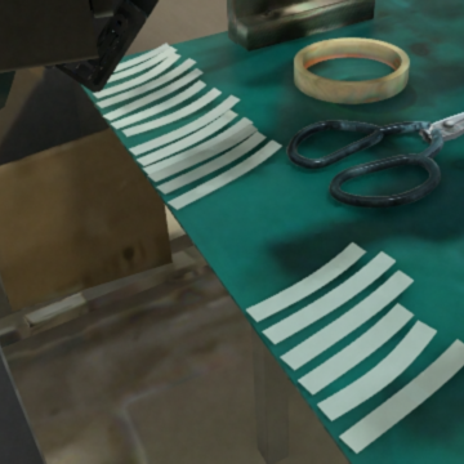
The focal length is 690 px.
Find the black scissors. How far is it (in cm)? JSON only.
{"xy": [440, 133], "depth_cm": 53.2}
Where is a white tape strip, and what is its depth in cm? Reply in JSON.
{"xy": [369, 388], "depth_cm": 36.0}
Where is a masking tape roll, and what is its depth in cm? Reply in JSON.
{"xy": [303, 76], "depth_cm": 61.2}
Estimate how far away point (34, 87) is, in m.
1.433
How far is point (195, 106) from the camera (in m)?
0.605
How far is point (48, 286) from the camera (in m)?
1.226
